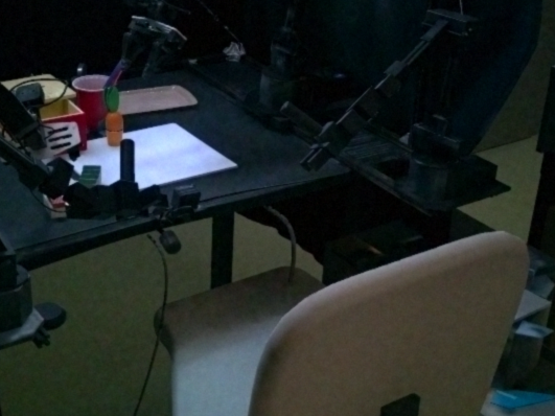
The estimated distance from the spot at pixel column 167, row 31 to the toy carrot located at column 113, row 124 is 0.8 ft.
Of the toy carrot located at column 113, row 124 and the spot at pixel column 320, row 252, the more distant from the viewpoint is the spot at pixel column 320, row 252.
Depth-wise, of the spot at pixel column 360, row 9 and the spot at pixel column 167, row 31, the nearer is the spot at pixel column 167, row 31.
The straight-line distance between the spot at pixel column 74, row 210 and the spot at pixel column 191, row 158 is 2.1 ft.
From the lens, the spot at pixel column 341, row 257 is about 7.3 ft away.
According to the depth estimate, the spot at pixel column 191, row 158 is 7.0 ft from the camera.
